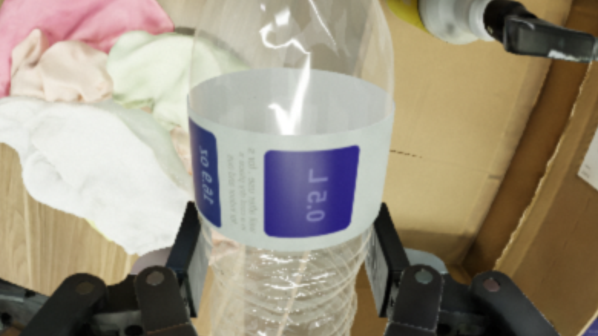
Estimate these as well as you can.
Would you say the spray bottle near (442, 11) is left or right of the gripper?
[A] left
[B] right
B
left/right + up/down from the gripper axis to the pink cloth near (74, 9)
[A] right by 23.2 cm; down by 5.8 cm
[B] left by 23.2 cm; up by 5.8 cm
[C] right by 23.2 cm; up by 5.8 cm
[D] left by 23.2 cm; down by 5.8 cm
B
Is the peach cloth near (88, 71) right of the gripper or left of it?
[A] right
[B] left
B
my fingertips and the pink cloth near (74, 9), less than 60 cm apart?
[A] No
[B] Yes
B
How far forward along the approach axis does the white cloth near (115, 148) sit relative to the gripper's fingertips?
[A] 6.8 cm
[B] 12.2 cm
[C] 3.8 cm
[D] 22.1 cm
D
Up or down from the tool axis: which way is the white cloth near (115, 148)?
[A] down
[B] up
A
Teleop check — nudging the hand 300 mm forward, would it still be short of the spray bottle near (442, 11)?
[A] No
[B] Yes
A
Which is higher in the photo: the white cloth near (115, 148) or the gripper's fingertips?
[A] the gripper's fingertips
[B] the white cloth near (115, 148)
B
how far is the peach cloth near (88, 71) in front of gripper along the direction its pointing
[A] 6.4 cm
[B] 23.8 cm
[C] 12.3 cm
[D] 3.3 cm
B
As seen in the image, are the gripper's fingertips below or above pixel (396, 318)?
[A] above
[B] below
A
